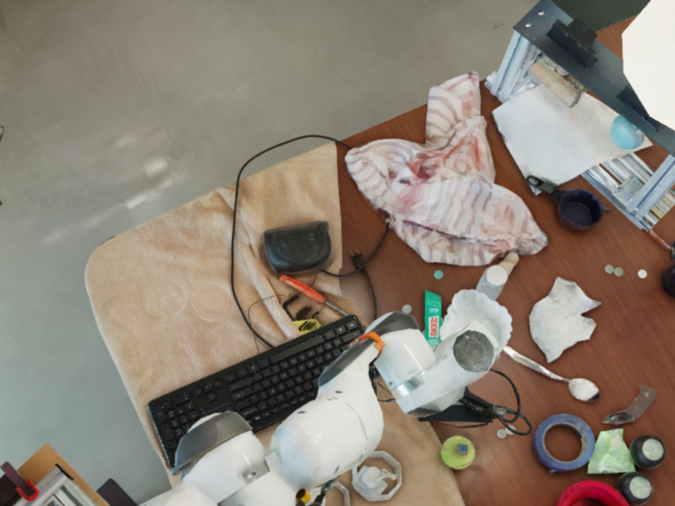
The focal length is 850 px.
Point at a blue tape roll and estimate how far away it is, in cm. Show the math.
Position in the image: (584, 432)
Opposite edges: (537, 456), (590, 429)
Span in the image = √((590 − 537)² + (456 − 429)²) = 59 px
True span ≈ 11.6 cm
Depth = focal length × true span ÷ span in the image = 850 × 11.6 ÷ 59 = 167.1 cm
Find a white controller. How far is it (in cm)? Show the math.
Position in the image: (371, 482)
Opposite edges: (360, 494), (395, 459)
Span in the image = √((395 − 360)² + (494 − 459)²) = 49 px
True span ≈ 9.4 cm
Depth = focal length × true span ÷ span in the image = 850 × 9.4 ÷ 49 = 163.1 cm
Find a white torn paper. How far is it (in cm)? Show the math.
Position in the image: (565, 317)
Opposite edges: (537, 302), (584, 340)
Span in the image = √((584 − 537)² + (340 − 302)²) = 60 px
True span ≈ 12.1 cm
Depth = focal length × true span ÷ span in the image = 850 × 12.1 ÷ 60 = 171.4 cm
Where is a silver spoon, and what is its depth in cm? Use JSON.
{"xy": [585, 393], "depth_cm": 169.7}
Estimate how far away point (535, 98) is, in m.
1.83
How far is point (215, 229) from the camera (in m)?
1.78
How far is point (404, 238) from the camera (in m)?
1.79
